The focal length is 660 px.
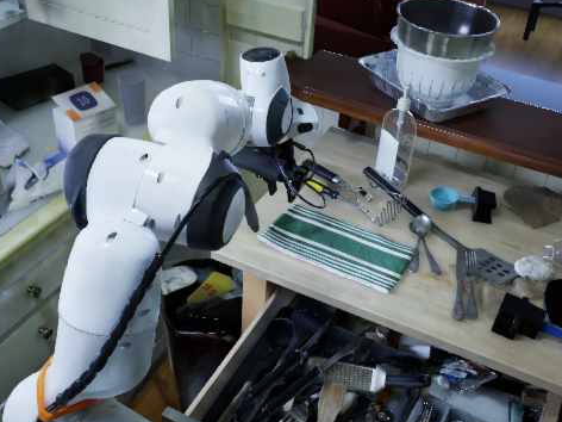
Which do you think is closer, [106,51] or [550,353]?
[550,353]

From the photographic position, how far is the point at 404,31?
5.274ft

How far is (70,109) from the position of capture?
1646 millimetres

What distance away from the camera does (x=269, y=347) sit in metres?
1.46

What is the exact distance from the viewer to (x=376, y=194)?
1.66m

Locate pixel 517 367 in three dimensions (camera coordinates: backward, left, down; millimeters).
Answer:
(-1224, -443, 294)

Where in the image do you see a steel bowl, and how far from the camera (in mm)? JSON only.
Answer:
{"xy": [448, 25], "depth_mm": 1753}

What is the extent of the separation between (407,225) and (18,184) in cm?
92.1

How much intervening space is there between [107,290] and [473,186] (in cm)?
123.6

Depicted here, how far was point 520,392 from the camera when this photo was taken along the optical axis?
1.40 m

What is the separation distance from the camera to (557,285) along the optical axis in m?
1.40

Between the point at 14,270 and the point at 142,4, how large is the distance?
2.148 ft

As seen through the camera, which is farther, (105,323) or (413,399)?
(413,399)

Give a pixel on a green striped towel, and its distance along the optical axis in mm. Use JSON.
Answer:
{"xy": [314, 243], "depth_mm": 1477}

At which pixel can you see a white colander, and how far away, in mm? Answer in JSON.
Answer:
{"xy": [413, 67], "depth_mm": 1632}

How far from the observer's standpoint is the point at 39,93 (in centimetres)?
193.1

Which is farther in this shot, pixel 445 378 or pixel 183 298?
pixel 183 298

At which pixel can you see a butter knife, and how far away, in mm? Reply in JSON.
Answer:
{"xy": [462, 261], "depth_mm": 1451}

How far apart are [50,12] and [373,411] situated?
45.41 inches

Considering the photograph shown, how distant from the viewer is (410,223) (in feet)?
5.11

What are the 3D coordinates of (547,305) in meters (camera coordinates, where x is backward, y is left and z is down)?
(-1.350, -0.551, 0.196)
